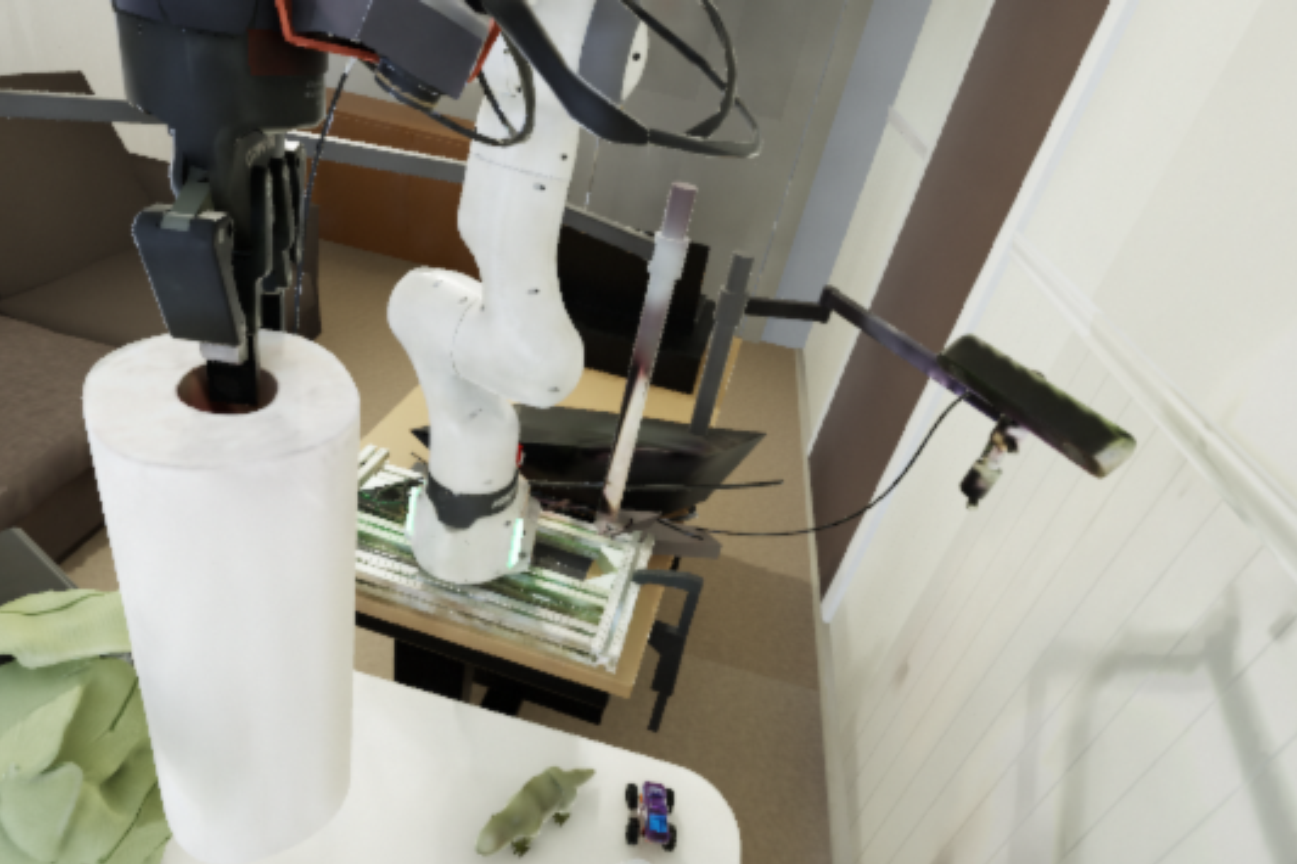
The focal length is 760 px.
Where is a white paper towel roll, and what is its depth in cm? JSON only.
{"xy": [242, 551], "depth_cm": 31.6}
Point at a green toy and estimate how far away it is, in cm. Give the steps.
Pixel: (548, 801)
Edges: (481, 856), (588, 766)
Apparent size = √((588 − 481)² + (856 − 766)²) = 140 px
Physical size ≈ 15.1 cm
Distance = focal length × physical size ÷ apparent size = 760 × 15.1 ÷ 140 = 82.0 cm
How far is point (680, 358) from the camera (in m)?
1.623
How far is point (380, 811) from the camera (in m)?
0.803
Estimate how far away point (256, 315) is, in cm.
33.0
